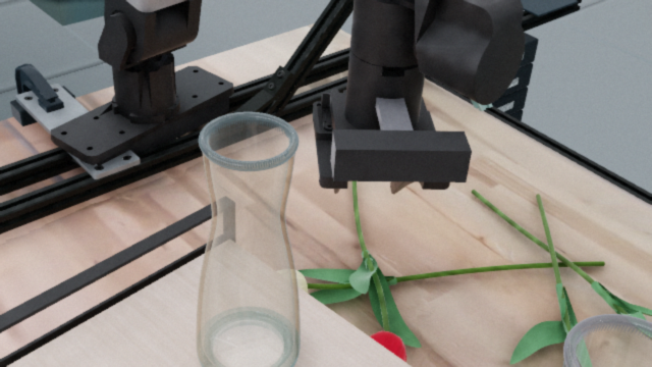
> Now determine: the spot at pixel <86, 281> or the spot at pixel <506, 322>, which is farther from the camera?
spot at pixel <506, 322>
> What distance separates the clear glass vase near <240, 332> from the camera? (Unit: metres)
0.442
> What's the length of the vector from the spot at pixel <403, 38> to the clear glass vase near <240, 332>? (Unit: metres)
0.253
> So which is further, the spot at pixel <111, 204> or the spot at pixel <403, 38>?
spot at pixel <111, 204>
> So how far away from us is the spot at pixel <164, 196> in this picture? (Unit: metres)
0.851
